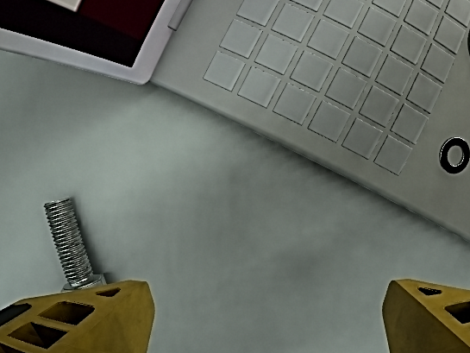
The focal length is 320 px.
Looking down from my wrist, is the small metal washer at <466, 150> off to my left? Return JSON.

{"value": false}

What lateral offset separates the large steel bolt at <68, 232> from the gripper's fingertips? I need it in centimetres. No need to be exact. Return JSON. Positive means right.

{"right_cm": -12}

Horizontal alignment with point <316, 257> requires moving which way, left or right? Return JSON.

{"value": "right"}

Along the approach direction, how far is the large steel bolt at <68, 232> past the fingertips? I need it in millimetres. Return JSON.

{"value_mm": 74}

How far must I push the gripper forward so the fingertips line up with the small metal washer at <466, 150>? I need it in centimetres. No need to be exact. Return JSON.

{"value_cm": 7}

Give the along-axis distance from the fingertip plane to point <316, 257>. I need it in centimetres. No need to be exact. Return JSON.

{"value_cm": 8}

